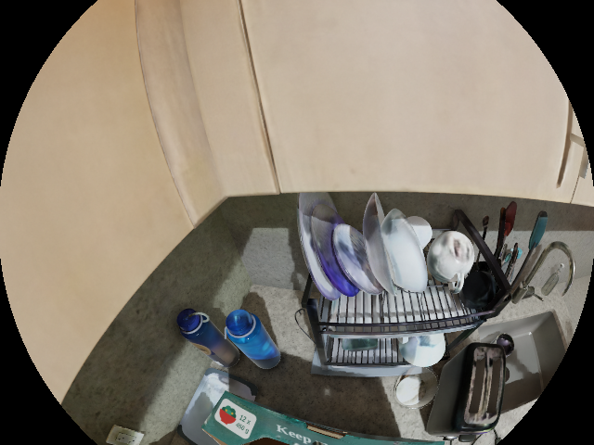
Can you tell how far the dish rack at pixel 316,313 is from the camera?
Options: 22 centimetres | 32 centimetres | 46 centimetres
32 centimetres
Camera-to-round mug at pixel 441,260 range?
Options: 75 centimetres | 341 centimetres | 160 centimetres | 35 centimetres
35 centimetres
Need depth of the dark blue water bottle at pixel 200,324 from the camera.
Options: 45 centimetres | 21 centimetres
45 centimetres
closer one? point 166,154 / the shallow bowl at pixel 380,252
Options: the shallow bowl at pixel 380,252 | point 166,154
point 166,154
